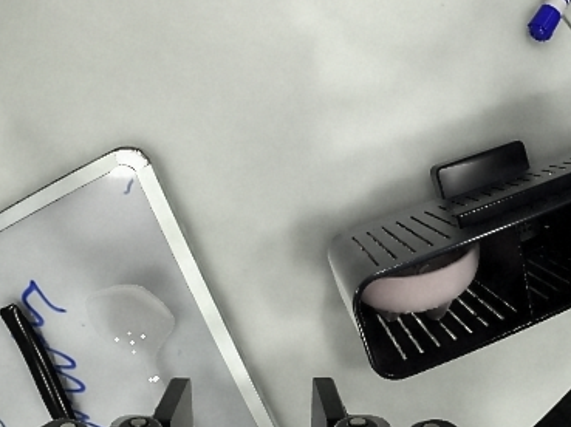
The black spoon near (25, 330) is how far from the camera?
321mm.
Could you estimate how far the clear spoon near (138, 310) is from the camera?
319mm.
Report the point-to-point distance between the black spoon near (25, 330) and the point at (488, 375).
373mm.
Report the depth value at the point at (483, 34).
335mm.
distance camera the point at (488, 375)
371mm.
